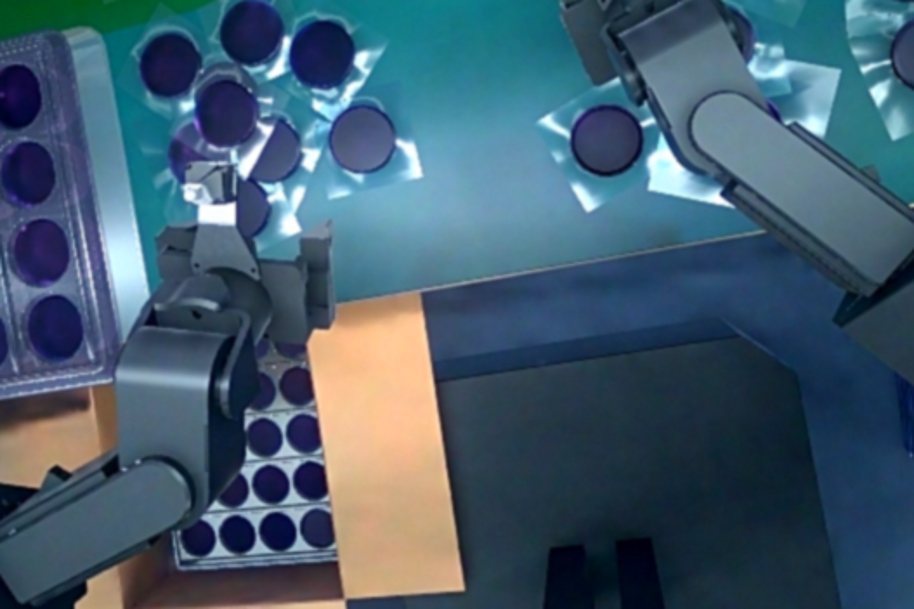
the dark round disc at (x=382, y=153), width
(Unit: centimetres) 8.9
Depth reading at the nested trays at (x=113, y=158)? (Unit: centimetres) 85.0
